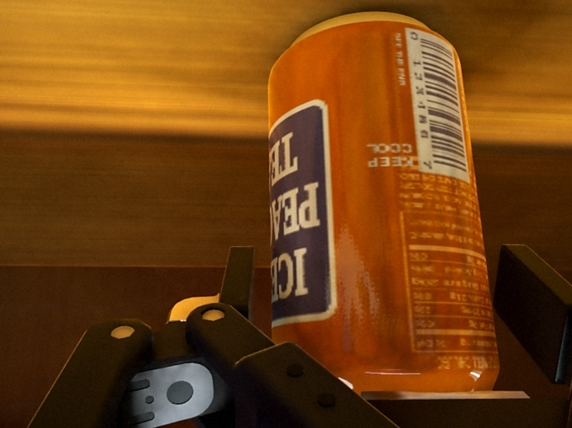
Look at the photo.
The camera sees the spot at [423, 180] at a depth of 0.13 m.
Measured from the camera, the spot at [77, 180] is 0.28 m away.
The distance from the camera to the spot at [47, 361] is 0.47 m.
